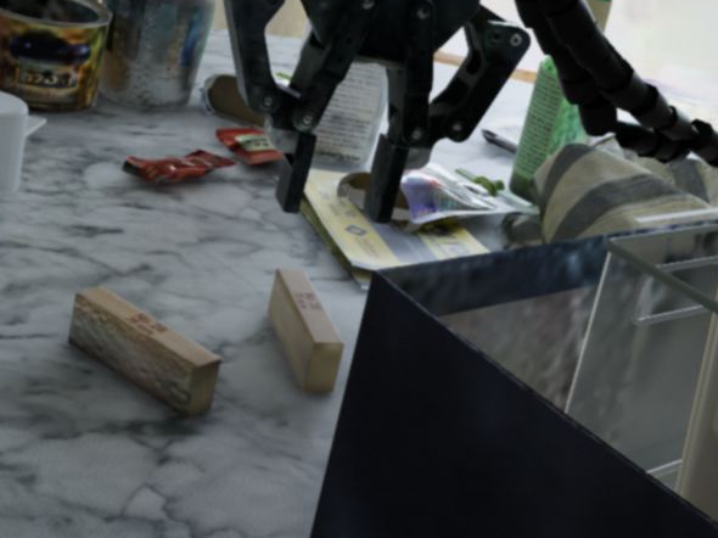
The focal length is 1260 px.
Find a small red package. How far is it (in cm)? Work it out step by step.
Pixel: (185, 168)
Edge pixels: (125, 172), (231, 160)
Apparent size = sqrt((231 - 125)^2 + (172 - 160)^2) = 107 px
True size: about 6.8 cm
Distance from the camera = focal length * true size / apparent size = 1260 * 6.8 / 107 = 80.1 cm
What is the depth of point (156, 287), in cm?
62.6
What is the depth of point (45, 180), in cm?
71.9
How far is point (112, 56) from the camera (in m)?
0.868
